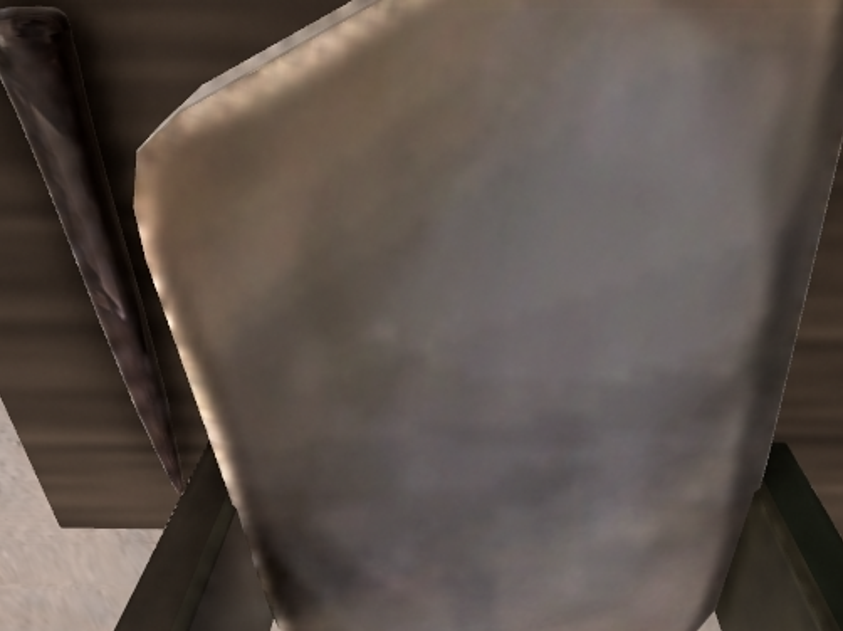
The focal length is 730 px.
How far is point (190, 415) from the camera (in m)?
0.165
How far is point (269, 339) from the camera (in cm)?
6.4
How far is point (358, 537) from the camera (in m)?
0.080
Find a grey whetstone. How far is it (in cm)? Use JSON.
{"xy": [563, 198], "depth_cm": 5.8}
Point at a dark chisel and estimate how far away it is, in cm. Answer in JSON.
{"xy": [103, 260], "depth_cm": 13.4}
